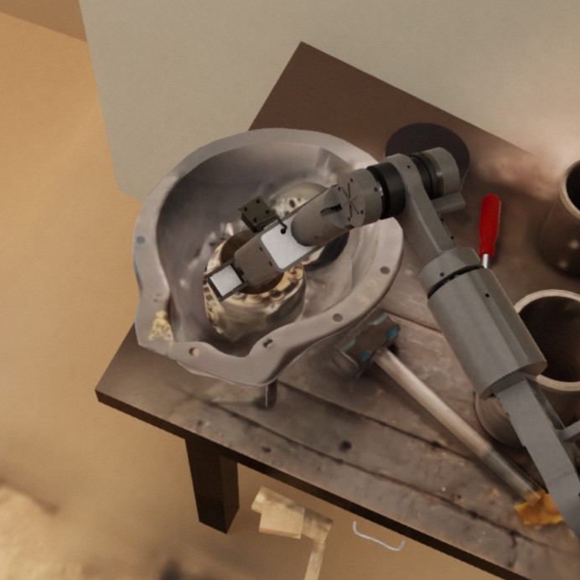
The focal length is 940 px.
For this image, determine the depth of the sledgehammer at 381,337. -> 1169 mm
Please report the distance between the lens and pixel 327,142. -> 1150 mm
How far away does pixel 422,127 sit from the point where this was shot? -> 1319 mm
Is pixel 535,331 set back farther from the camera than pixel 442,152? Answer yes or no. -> yes
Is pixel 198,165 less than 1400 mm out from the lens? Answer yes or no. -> yes
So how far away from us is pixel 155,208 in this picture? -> 1092 mm
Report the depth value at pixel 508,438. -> 1132 mm
